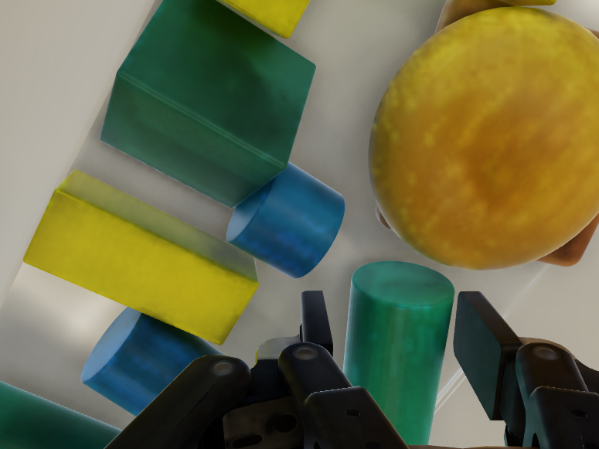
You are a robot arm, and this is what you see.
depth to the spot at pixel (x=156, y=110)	12.5 cm
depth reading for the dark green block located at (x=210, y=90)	12.9 cm
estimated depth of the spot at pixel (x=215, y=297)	15.4 cm
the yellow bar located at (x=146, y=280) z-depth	14.9 cm
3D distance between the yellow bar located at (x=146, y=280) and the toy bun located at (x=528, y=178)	10.3 cm
